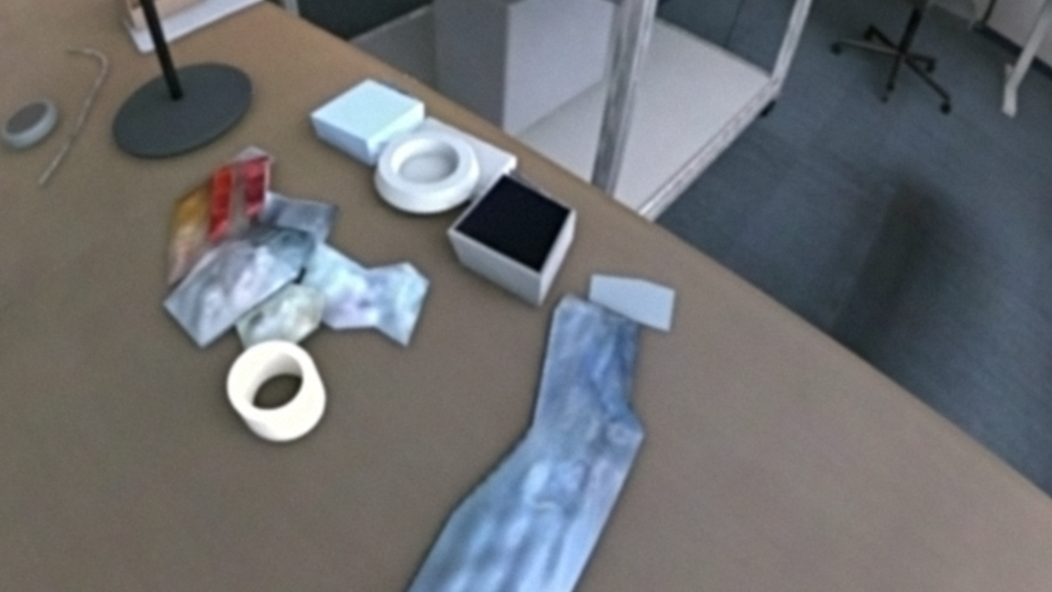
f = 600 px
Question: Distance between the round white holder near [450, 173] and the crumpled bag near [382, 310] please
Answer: The distance is about 0.178m.

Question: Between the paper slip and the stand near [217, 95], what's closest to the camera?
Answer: It looks like the paper slip is nearer.

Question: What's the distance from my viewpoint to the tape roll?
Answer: I'd say 0.468m.

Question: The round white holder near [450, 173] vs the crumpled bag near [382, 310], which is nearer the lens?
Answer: It's the crumpled bag.

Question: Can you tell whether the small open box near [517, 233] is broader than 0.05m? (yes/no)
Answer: yes

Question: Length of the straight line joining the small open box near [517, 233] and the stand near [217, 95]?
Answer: The distance is about 0.455m.

